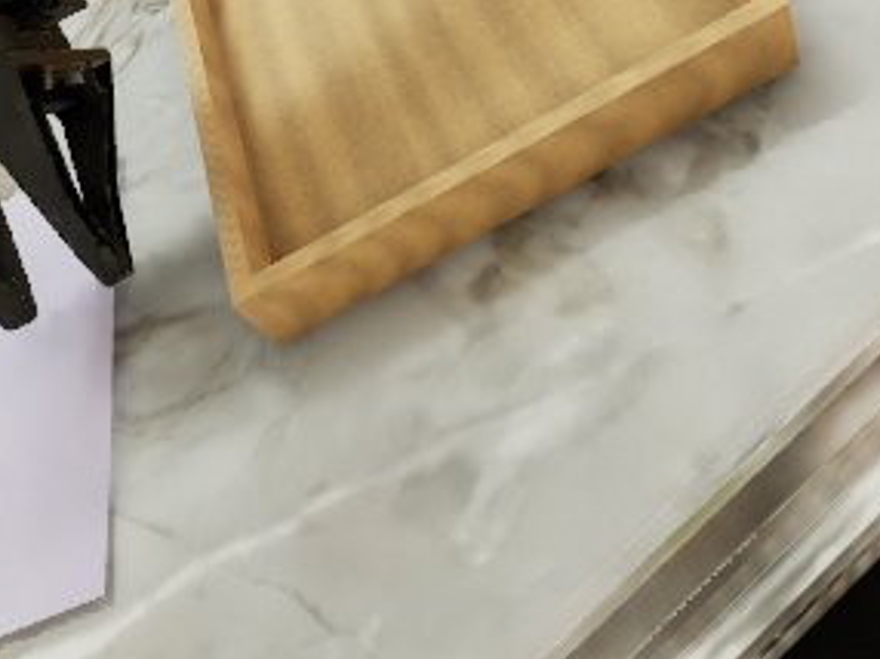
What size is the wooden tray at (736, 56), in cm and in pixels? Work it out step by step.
Physical size ≈ 18.2 cm
Opposite edges: (270, 307), (793, 22)
Size in the image = sqrt((793 - 270)^2 + (307 - 22)^2) = 596 px
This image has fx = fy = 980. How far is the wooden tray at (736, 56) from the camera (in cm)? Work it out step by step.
Depth = focal length * physical size / size in the image = 980 * 18.2 / 596 = 29.9 cm
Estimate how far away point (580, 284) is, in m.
0.292
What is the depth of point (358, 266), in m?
0.306
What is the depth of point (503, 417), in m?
0.278
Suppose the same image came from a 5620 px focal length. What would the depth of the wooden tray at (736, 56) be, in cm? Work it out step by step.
Depth = focal length * physical size / size in the image = 5620 * 18.2 / 596 = 171.6 cm
